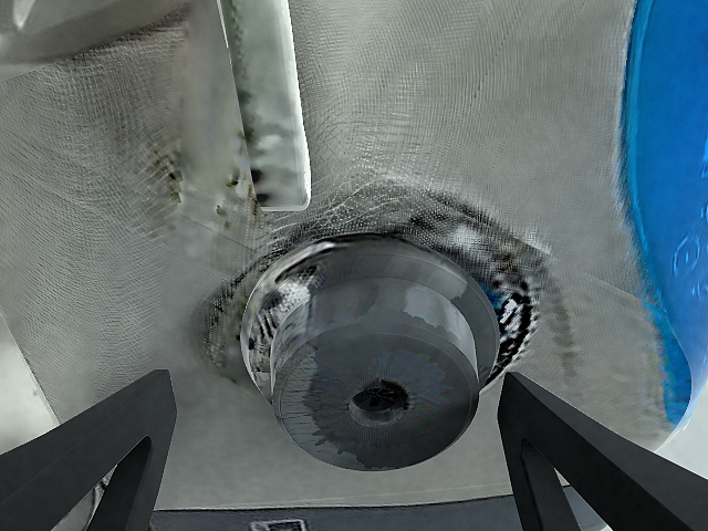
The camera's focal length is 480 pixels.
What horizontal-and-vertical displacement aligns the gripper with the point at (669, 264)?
right by 79 millimetres; up by 25 millimetres
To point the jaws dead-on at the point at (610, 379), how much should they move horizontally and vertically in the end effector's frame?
right by 74 millimetres; down by 10 millimetres
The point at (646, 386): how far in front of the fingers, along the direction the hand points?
14 millimetres
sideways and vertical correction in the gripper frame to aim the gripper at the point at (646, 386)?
right by 84 millimetres; down by 12 millimetres
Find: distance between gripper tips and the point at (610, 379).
76 millimetres
